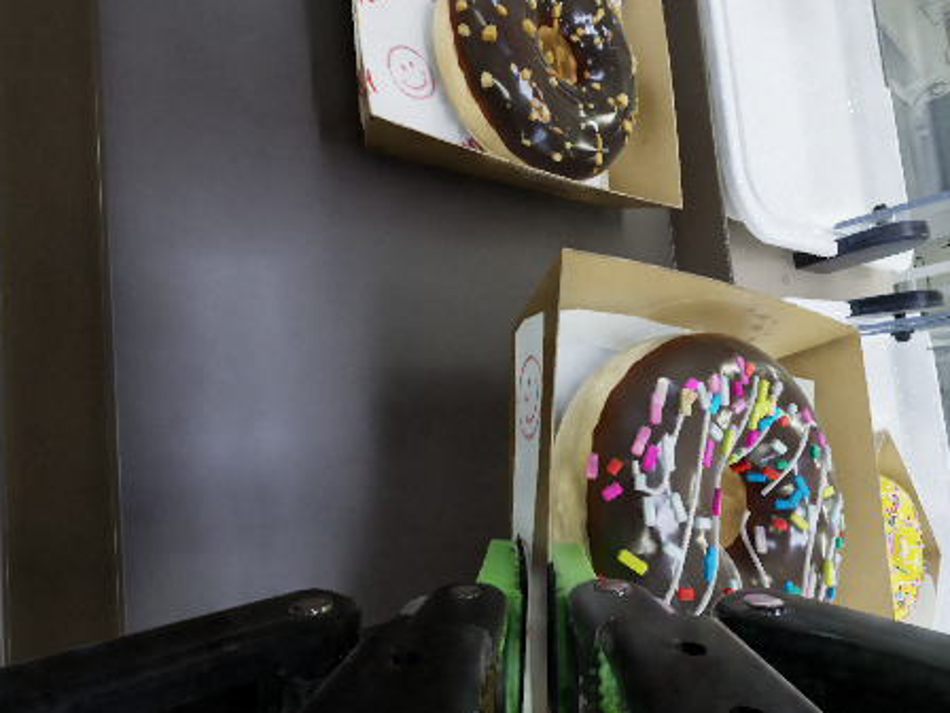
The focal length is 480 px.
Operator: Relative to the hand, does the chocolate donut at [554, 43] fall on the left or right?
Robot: The chocolate donut at [554, 43]? right.
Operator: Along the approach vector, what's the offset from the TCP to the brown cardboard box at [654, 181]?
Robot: 9.4 centimeters more.
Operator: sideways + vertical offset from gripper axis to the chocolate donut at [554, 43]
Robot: To line the gripper up with the chocolate donut at [554, 43] in its own frame, it should move 1.0 centimeters to the right and 19.5 centimeters up.
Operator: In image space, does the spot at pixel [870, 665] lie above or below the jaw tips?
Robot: In the image, the spot at pixel [870, 665] is below the jaw tips.
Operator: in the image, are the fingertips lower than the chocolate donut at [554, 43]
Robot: Yes.
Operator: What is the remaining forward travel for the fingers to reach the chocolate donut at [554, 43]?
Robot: It's 6.2 centimeters.
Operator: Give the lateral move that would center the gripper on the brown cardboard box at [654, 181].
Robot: 5.8 centimeters to the right to line up with the brown cardboard box at [654, 181].
